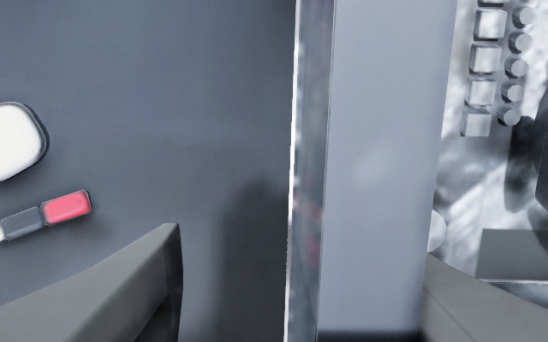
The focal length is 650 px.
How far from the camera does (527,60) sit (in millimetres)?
235

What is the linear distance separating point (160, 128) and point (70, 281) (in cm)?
44.4

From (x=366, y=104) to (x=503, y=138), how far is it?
0.190 metres

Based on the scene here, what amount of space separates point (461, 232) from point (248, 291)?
0.766ft

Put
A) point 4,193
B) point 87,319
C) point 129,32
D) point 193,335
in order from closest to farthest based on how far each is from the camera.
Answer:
1. point 87,319
2. point 193,335
3. point 4,193
4. point 129,32

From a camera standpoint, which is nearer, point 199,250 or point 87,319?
point 87,319

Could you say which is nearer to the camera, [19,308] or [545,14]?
[19,308]

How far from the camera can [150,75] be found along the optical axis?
1.774 feet

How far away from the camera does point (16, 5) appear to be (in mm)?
571

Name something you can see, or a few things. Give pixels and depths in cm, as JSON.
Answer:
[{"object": "red usb drive", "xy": [53, 215], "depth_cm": 47.9}]

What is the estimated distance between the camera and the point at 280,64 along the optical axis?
546mm

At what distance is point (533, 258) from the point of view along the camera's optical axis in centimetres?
26.3

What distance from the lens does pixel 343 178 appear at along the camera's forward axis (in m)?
0.075

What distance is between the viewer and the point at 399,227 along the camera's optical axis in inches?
3.03

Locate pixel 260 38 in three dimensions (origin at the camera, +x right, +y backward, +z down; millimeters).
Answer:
(-11, -557, -114)

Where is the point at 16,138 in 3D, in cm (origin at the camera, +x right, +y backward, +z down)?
(-19.6, -49.3, -2.5)

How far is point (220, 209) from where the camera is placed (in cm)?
49.1
